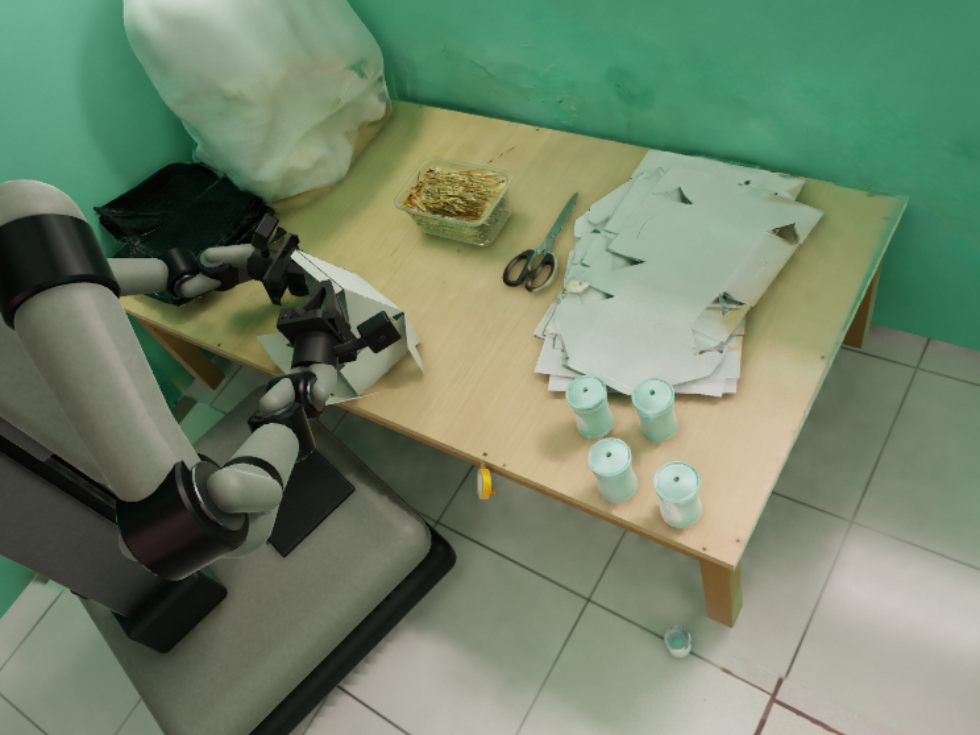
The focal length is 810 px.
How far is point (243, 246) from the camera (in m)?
1.281
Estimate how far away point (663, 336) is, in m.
1.105
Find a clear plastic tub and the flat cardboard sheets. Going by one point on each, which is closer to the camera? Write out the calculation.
Clear plastic tub: pixel (497, 210), depth: about 128.1 cm
Flat cardboard sheets: pixel (707, 253), depth: about 115.9 cm
Depths: 115.9 < 128.1
Closer: flat cardboard sheets
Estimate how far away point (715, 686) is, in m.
1.168
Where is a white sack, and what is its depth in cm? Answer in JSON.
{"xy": [189, 16], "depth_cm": 118.5}
